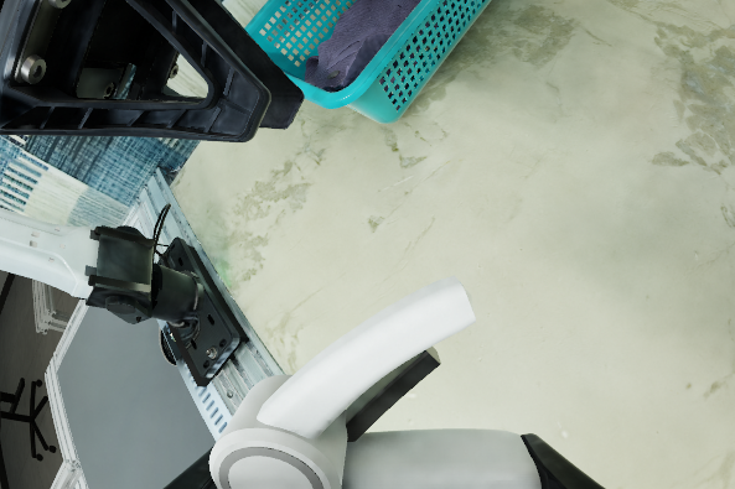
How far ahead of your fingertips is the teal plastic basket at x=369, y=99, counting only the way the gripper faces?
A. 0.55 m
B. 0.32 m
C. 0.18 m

B. 0.32 m

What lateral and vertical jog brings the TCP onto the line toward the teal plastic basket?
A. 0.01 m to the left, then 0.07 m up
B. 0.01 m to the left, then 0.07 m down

A. 0.01 m to the left, then 0.07 m up

